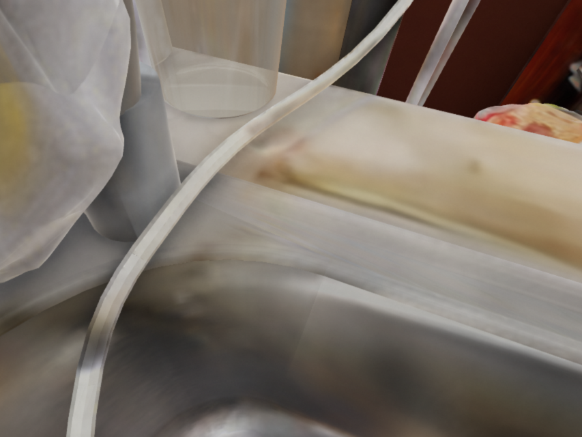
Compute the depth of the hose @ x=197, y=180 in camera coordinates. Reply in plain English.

That's 103 millimeters.

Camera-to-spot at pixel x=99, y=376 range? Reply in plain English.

84 millimeters, roughly.

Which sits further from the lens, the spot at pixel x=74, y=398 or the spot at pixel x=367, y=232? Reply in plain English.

The spot at pixel x=367, y=232 is more distant.

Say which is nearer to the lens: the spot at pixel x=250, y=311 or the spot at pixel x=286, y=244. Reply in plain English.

The spot at pixel x=286, y=244.

